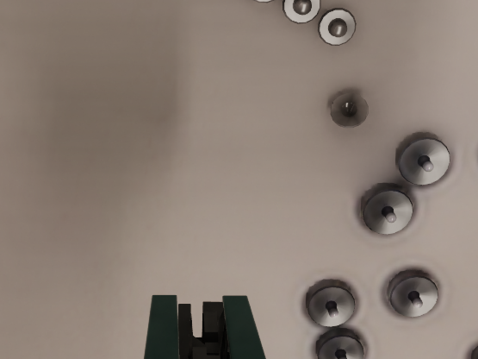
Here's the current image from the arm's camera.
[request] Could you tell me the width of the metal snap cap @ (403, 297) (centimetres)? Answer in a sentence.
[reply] In reality, the metal snap cap @ (403, 297) is 1.2 cm wide.
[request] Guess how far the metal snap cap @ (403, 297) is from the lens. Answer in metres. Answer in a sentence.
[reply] The metal snap cap @ (403, 297) is at a depth of 0.203 m.
